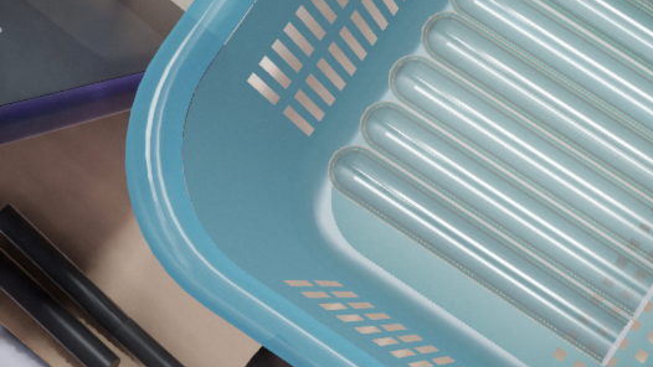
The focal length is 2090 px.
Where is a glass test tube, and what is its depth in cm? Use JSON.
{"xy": [615, 285], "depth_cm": 45.0}
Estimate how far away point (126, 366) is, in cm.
46.7
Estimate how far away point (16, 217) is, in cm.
46.3
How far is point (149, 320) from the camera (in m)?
0.469
